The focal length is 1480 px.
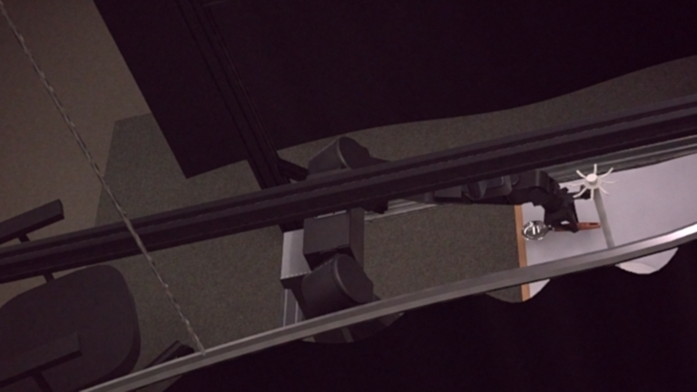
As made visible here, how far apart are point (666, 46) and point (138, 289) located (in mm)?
1999

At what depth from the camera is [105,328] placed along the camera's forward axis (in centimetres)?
432.3

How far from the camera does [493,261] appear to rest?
4.711 m

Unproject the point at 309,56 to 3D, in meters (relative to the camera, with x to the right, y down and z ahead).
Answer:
(-0.137, -0.482, 5.127)

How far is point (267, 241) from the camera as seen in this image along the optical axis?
16.712 ft

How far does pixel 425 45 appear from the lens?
16.527 feet

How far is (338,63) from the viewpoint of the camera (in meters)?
5.127

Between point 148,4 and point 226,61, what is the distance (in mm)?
549

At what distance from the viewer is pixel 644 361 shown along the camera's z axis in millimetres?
1942

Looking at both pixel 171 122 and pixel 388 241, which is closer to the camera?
pixel 388 241

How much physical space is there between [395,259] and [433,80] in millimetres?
694

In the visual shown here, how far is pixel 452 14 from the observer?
4911mm

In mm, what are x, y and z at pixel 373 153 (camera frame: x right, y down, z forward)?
(88, -150, 5248)

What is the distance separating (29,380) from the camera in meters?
4.268

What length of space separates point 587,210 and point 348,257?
2.827 ft

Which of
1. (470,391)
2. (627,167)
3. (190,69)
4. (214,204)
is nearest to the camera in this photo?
(470,391)

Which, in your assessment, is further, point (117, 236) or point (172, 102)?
point (172, 102)
